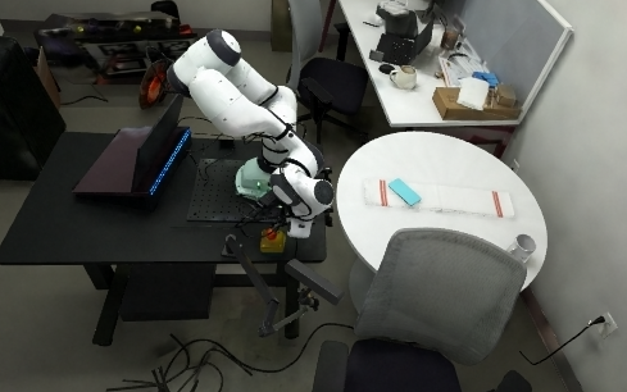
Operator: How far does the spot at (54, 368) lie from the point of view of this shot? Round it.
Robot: 2.0m
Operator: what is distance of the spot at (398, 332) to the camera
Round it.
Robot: 1.7m
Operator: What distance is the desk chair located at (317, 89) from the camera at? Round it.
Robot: 2.3m
